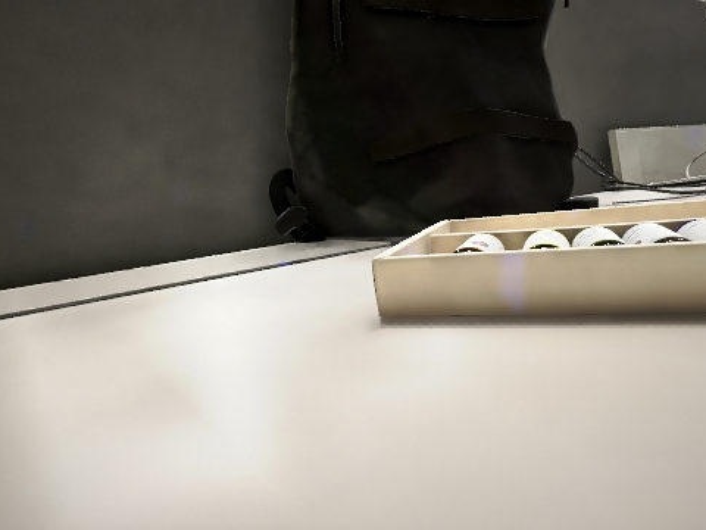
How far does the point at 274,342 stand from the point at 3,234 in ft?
1.315

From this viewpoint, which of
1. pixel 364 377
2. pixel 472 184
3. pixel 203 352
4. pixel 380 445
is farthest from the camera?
pixel 472 184

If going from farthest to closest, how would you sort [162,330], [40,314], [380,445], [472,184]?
[472,184]
[40,314]
[162,330]
[380,445]

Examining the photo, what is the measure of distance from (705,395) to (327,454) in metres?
0.094

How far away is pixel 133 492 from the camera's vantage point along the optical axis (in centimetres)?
11.3

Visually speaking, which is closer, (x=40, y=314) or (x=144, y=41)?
(x=40, y=314)

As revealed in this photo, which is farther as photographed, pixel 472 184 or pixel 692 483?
pixel 472 184

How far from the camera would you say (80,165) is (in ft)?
1.705

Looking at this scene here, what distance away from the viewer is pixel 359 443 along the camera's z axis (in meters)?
0.124

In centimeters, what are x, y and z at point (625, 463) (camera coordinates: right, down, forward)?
(5.4, 3.9, 10.4)

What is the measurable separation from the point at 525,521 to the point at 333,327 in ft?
0.477

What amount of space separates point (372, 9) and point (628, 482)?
0.544 metres

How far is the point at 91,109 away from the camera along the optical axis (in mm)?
522

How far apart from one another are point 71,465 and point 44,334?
173 millimetres

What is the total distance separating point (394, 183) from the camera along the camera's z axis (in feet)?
1.758

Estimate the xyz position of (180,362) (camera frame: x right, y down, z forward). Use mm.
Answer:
(-66, 37, 202)

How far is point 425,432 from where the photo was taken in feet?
0.413

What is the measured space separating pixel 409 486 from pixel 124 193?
0.517m

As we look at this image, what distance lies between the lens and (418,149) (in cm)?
52.9

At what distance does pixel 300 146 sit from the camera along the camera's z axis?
568 mm

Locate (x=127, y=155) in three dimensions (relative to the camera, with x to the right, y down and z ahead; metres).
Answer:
(-0.231, -0.112, 0.543)

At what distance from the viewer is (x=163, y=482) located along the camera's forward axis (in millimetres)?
116

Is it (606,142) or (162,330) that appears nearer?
(162,330)
